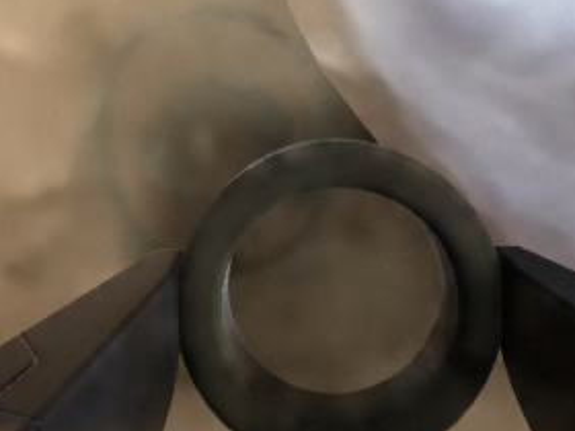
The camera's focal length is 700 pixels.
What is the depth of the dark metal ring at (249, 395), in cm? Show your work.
True size ≈ 4.8 cm
Edges: (178, 304), (502, 304)
Apparent size = 502 - 178 = 324 px
Distance from the camera = focal length * true size / apparent size = 700 * 4.8 / 324 = 10.4 cm
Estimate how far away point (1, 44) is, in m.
0.16
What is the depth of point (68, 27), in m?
0.16
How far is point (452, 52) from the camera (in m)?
0.11
